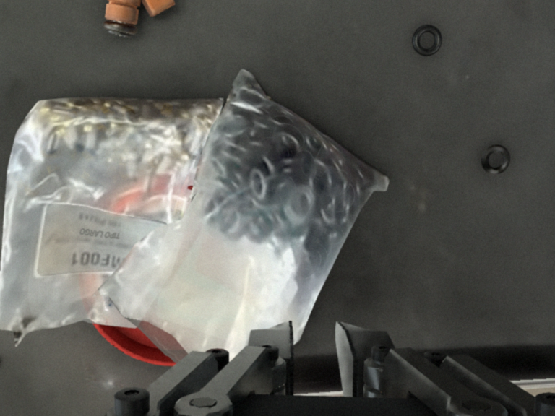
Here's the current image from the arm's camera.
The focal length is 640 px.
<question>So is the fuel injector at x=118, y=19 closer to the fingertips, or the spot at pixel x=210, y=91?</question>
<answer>Of the fuel injector at x=118, y=19 and the spot at pixel x=210, y=91, the fingers are closer to the spot at pixel x=210, y=91.</answer>
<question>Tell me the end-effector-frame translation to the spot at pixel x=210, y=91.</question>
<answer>In the end effector's own frame, reaching the spot at pixel x=210, y=91 takes a move of 4.5 centimeters to the left, 9.1 centimeters up and 7.2 centimeters forward.</answer>
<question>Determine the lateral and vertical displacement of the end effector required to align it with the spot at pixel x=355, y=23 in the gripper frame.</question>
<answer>The end effector points straight at the spot at pixel x=355, y=23 after shifting 2.2 centimeters to the right and 12.3 centimeters up.</answer>
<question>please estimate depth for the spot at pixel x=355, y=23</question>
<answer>The spot at pixel x=355, y=23 appears at a camera distance of 29.8 centimeters.</answer>
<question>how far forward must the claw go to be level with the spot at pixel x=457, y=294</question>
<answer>Looking down the gripper's axis, the fingertips are behind the spot at pixel x=457, y=294 by 9.9 centimeters.</answer>
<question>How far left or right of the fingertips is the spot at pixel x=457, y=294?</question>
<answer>To be in line with the spot at pixel x=457, y=294, the fingertips should slide 7.9 centimeters to the right.</answer>
